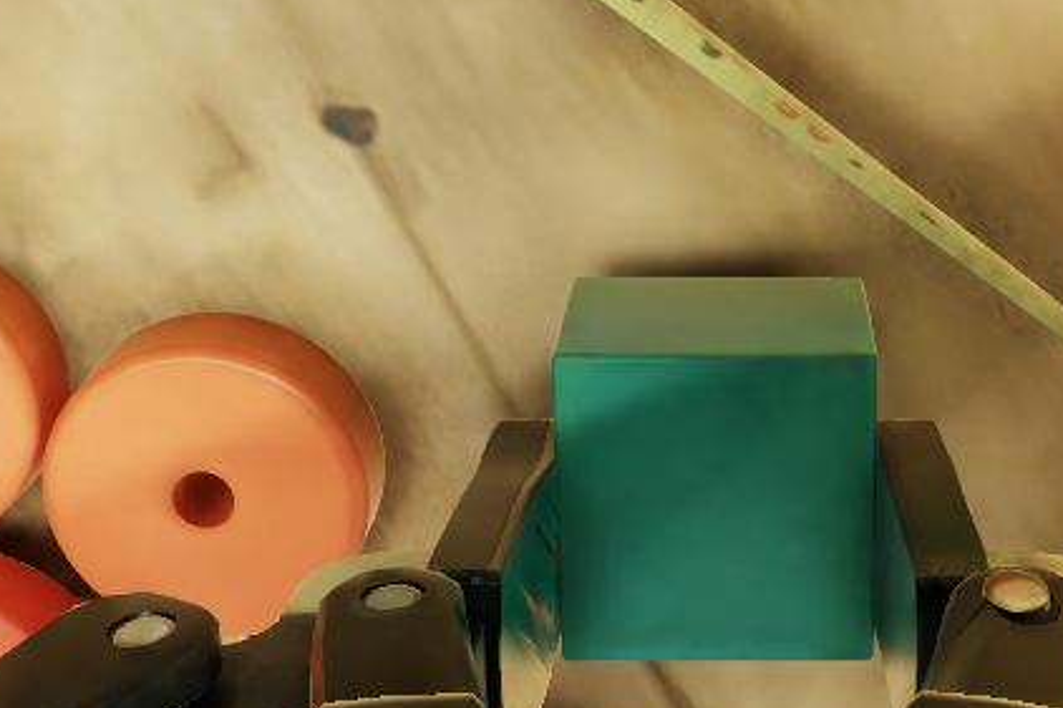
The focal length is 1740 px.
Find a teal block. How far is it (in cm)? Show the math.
Pixel: (749, 560)
Edges: (715, 277), (715, 660)
Span in the image = 660 - 277 = 383 px
Physical span ~ 4.0 cm
Depth = focal length * physical span / span in the image = 1740 * 4.0 / 383 = 18.2 cm
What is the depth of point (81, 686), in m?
0.127
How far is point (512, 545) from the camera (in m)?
0.154
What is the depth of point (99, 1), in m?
0.191
